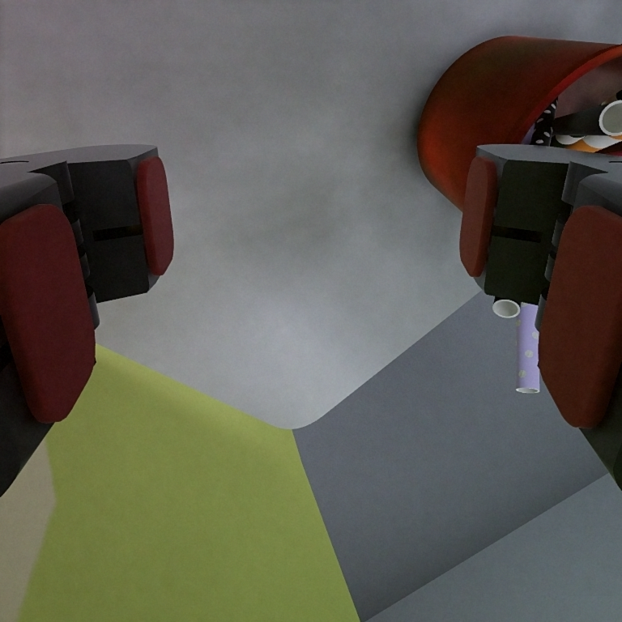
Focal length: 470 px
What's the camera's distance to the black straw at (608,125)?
~15.3 cm
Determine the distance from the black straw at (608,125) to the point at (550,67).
~5.5 cm
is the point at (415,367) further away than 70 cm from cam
yes
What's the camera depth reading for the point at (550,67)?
~19.2 cm
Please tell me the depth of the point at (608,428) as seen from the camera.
~7.0 cm
